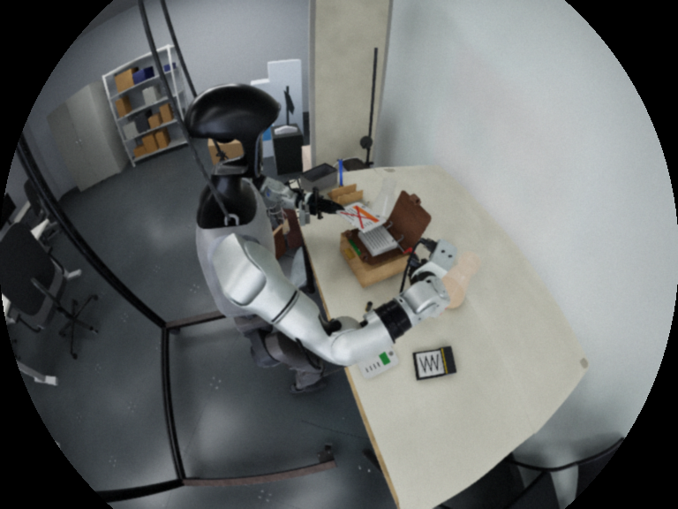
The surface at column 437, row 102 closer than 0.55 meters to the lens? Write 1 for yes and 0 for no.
0
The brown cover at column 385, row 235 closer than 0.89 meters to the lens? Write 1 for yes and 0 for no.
1
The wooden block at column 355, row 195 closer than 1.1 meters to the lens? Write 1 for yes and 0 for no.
1
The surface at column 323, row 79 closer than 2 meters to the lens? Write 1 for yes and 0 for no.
1
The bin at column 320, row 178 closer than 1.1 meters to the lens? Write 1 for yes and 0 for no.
1
